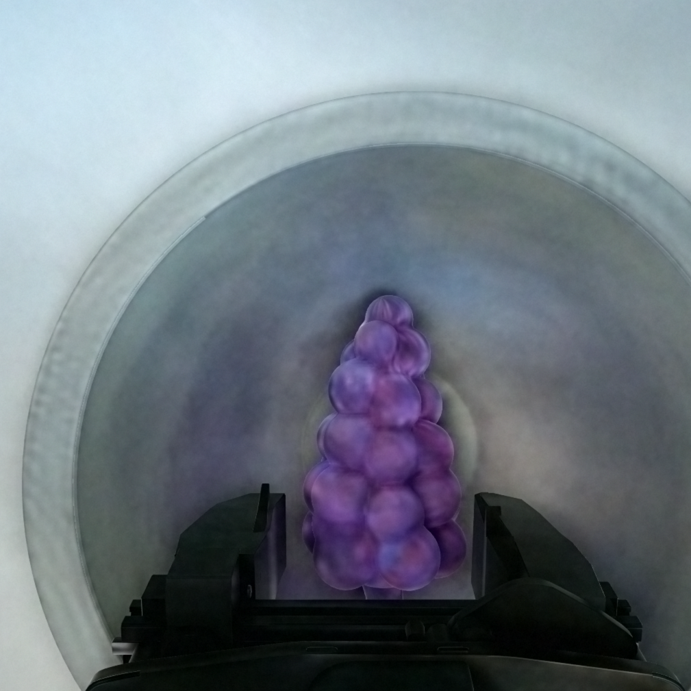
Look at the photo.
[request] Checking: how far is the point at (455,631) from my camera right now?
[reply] roughly 14.5 cm
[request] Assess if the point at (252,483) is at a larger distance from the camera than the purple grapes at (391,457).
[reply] yes
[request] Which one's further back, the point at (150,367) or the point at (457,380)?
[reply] the point at (457,380)
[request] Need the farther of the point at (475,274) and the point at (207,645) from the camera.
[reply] the point at (475,274)
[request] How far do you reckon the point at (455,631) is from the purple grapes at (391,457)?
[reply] roughly 5.5 cm
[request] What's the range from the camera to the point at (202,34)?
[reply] roughly 17.1 cm
